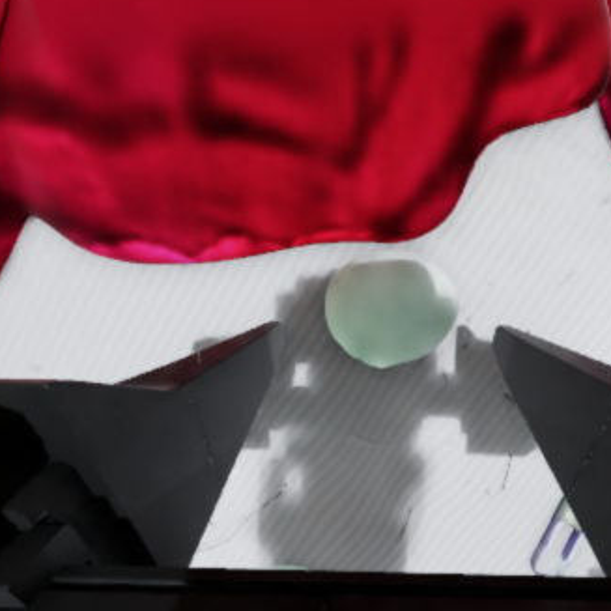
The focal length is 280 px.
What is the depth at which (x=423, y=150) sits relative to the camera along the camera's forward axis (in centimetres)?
11.5

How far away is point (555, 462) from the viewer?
0.060 meters

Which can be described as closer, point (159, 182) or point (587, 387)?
point (587, 387)

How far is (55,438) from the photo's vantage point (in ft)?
0.167

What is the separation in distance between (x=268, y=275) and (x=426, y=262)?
86mm

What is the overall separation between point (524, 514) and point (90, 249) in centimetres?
28.6

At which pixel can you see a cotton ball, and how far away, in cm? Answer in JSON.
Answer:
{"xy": [365, 299], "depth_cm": 11.4}

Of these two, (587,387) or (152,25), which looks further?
(152,25)

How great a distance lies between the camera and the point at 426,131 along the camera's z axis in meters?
0.114

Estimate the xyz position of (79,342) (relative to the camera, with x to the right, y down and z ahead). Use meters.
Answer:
(-0.117, 0.023, 0.195)

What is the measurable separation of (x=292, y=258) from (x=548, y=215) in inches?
5.42

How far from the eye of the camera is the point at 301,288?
6.17 inches

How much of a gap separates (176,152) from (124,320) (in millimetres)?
98

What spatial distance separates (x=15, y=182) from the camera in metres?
0.173

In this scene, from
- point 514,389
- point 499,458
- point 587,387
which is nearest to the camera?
point 587,387

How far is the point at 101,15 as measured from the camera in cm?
13.2

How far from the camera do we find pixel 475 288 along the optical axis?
0.427 feet

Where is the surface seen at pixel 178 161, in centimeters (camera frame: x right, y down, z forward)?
(-4.8, -6.2, 14.3)
